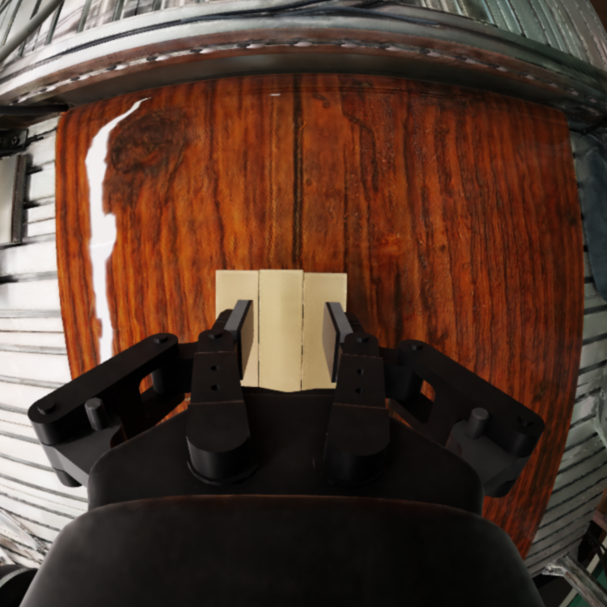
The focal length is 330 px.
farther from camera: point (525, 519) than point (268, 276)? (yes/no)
Yes
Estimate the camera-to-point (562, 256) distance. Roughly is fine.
31 cm
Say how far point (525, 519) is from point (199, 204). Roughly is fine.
61 cm
